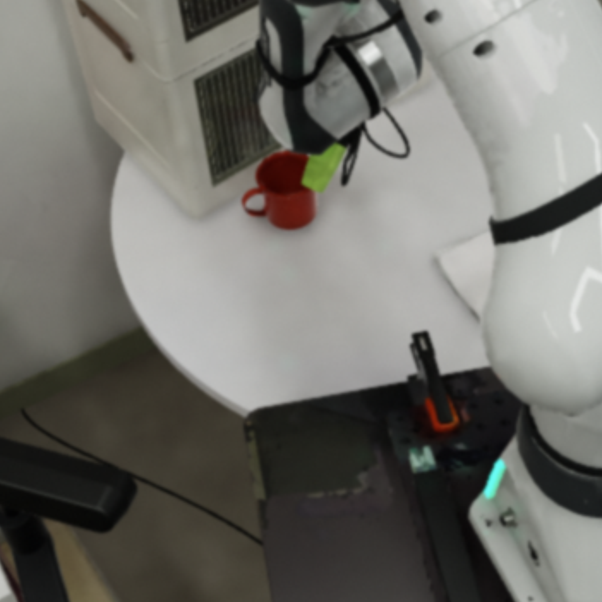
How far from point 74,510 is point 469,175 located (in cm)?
108.3

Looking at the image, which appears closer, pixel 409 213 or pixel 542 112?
pixel 542 112

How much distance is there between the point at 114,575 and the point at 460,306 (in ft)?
3.189

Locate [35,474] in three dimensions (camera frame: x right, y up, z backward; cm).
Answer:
(-16.5, -10.8, -66.7)

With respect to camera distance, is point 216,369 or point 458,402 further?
point 216,369

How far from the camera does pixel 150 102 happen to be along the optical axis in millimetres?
1478

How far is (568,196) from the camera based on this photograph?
657 mm

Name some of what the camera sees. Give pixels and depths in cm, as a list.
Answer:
- clamp (424, 354): 111.2 cm
- red mug (278, 203): 152.3 cm

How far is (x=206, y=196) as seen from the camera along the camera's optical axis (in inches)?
61.85

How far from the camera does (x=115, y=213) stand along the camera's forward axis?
1614mm

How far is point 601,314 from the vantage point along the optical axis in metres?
0.651

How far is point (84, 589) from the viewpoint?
154.6 cm

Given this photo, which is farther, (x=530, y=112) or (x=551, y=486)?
(x=551, y=486)

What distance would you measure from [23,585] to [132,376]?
162.0 centimetres

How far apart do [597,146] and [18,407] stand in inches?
72.01

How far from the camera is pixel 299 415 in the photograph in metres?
1.127

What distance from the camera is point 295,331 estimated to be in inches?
57.57

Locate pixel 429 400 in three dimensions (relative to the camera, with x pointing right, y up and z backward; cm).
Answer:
(13.2, -10.2, -110.8)
